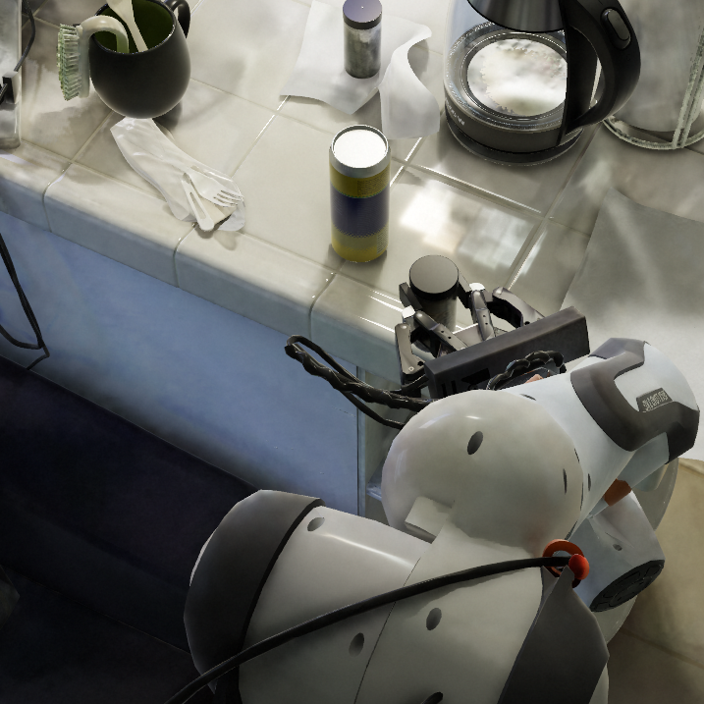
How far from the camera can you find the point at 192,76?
1.68 metres

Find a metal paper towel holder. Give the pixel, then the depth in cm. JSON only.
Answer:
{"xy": [613, 128], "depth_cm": 162.6}

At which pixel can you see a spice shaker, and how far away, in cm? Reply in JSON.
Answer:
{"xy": [355, 57], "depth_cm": 164.3}

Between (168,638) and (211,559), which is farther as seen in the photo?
(168,638)

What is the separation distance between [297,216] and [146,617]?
1.852 ft

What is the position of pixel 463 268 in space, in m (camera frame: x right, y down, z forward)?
(0.110, -0.082, 1.538)

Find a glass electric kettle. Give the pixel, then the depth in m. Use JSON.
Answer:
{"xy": [536, 86], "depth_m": 1.502}

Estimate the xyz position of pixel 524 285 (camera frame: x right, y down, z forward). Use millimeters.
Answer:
(168, -65, 1527)

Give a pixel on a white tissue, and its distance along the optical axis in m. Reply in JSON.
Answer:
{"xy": [323, 81], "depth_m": 1.671}

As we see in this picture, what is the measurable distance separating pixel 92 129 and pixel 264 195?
0.20 m

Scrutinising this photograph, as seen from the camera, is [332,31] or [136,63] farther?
[332,31]

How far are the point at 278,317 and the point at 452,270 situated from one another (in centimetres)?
23.5

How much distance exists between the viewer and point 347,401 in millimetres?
1630

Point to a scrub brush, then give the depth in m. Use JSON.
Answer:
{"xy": [75, 68], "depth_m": 1.592}

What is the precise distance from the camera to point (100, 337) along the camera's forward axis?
70.98 inches

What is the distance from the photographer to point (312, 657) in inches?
29.62

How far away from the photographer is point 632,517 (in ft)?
3.90

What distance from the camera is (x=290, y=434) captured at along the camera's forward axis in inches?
69.11

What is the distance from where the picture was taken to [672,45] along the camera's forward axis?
1.52m

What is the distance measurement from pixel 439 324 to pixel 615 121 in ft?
1.36

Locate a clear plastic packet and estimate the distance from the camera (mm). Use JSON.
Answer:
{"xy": [147, 137], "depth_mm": 1611}

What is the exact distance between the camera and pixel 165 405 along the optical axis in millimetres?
1858
